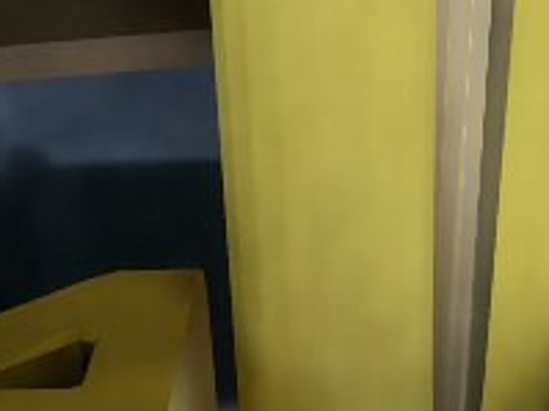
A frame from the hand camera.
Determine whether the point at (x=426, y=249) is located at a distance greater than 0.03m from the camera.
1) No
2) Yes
2)
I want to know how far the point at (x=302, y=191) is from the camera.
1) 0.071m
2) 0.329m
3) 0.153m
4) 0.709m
1)
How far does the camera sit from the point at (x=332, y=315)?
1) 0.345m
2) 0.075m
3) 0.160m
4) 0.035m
2)
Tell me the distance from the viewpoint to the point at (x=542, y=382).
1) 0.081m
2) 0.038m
1)
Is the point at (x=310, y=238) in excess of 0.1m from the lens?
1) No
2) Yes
1)
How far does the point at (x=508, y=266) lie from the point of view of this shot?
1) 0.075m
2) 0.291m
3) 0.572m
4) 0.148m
1)
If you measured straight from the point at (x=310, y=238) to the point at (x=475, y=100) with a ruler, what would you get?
0.009m.
